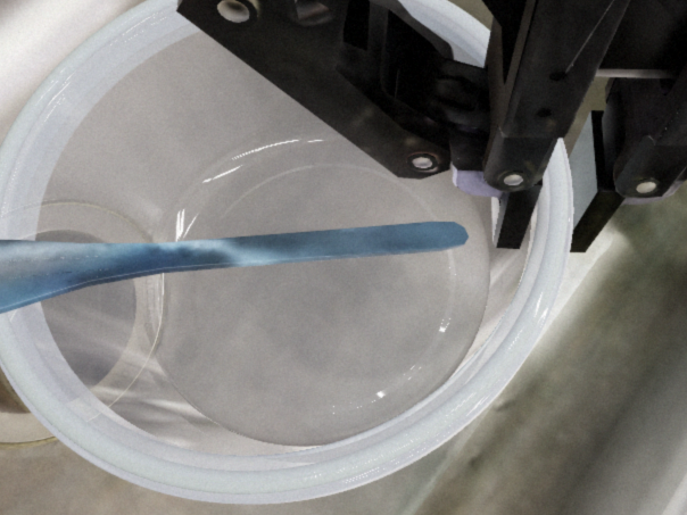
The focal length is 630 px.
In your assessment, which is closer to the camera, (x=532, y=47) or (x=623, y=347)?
(x=532, y=47)

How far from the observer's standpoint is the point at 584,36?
0.076m

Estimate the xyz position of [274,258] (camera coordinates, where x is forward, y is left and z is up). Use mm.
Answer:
(180, 18, 0)

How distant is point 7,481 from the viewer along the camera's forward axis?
0.290m

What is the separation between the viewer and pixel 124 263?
16.3 centimetres

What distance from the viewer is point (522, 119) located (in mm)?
95

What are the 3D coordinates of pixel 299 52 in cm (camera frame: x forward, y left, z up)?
(9.2, 0.6, 3.0)

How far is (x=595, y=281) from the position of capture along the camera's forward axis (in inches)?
10.90

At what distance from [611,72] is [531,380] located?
197 millimetres

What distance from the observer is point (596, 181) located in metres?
0.128

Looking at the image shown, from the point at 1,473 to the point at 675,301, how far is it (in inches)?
11.50

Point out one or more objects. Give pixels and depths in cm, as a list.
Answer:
- blue fork (10, 267): 15.3 cm

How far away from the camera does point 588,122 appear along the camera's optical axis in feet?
0.447

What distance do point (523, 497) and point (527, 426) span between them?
2.9cm

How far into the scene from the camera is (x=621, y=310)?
265mm

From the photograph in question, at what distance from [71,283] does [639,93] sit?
0.130 metres
